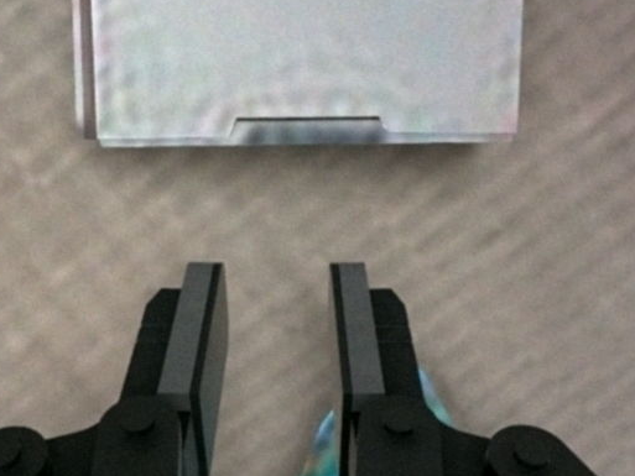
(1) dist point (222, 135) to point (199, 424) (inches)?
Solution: 2.7 in
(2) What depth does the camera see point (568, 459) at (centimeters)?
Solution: 10.9 cm
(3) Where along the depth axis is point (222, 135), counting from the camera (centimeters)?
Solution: 16.8 cm
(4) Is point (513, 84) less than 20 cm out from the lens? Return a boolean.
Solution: True
